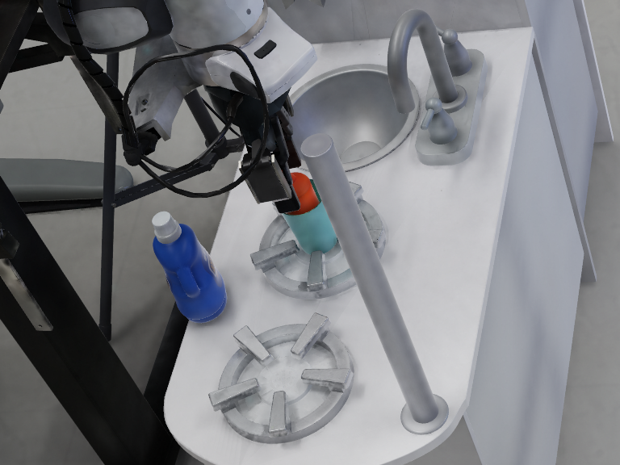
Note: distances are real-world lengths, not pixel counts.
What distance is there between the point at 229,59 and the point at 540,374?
600mm

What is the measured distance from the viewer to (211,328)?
1.62m

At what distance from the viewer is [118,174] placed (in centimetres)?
246.6

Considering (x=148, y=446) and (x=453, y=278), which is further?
(x=148, y=446)

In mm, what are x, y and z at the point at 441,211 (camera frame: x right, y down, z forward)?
(133, -22, 1639)

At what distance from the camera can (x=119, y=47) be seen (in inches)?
54.55

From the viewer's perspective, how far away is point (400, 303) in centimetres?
157.4

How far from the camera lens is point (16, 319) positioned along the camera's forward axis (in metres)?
1.80

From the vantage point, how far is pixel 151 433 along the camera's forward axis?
80.29 inches

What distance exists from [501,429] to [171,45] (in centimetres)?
50.8

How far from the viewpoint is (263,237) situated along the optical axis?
1.67 meters

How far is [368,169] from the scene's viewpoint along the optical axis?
1710 mm

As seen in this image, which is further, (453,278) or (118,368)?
(118,368)

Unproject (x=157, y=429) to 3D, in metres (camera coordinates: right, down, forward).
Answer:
(-0.193, 0.249, 2.054)

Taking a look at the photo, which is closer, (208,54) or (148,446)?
(208,54)

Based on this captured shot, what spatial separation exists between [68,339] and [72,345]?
0.01 meters

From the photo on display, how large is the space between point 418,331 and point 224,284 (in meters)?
0.21
